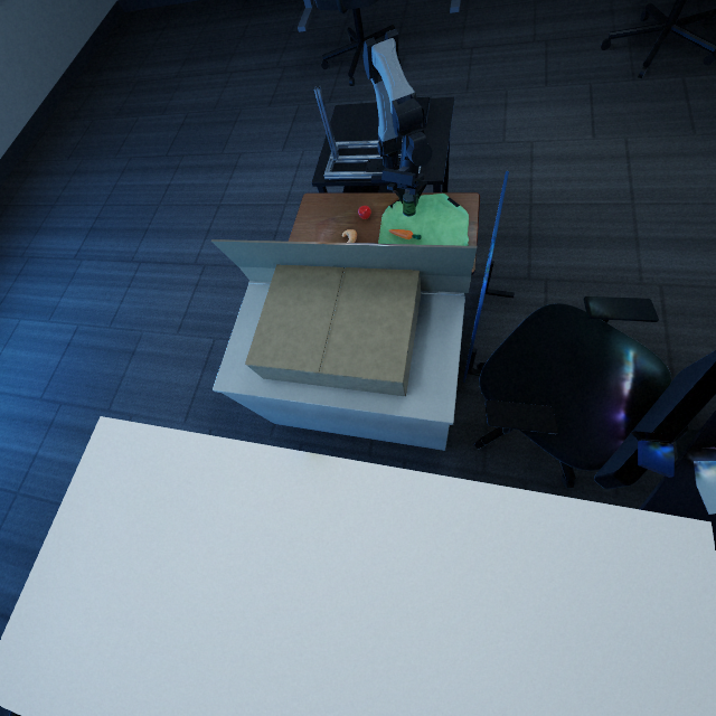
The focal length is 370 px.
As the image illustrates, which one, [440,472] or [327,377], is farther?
[440,472]

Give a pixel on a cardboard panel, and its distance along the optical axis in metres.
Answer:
(451, 265), 1.113 metres

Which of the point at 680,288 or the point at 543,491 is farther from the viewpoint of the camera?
the point at 680,288

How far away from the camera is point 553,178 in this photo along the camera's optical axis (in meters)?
2.108

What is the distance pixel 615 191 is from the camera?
199.5 centimetres

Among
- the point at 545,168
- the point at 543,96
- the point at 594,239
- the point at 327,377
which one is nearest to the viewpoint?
the point at 327,377

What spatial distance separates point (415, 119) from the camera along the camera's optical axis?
976mm

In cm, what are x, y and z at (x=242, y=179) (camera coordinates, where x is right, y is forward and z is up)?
(-82.1, 261.2, 126.5)

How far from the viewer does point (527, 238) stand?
1.983 metres

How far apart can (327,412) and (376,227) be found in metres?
0.677

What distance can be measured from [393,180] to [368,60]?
348mm

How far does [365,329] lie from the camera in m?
1.124

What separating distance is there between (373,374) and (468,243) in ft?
1.796

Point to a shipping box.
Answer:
(301,345)

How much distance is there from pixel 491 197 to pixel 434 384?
59.37 inches

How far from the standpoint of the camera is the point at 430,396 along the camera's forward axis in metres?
1.144

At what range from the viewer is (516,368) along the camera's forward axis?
1272mm

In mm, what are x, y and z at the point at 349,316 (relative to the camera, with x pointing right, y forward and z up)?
(-26, 1153, 131)

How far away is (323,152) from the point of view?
1565 millimetres

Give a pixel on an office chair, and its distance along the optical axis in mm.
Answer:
[592, 404], 1181 mm
